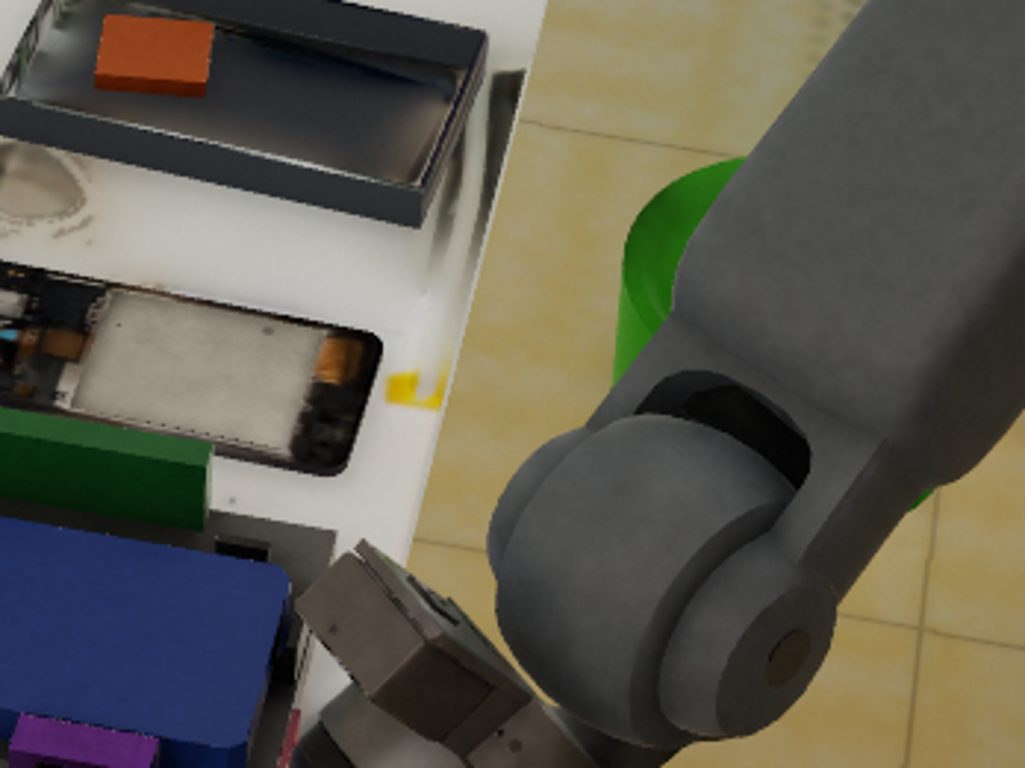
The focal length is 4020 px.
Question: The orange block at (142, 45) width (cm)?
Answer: 4

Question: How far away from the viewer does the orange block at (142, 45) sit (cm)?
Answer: 160

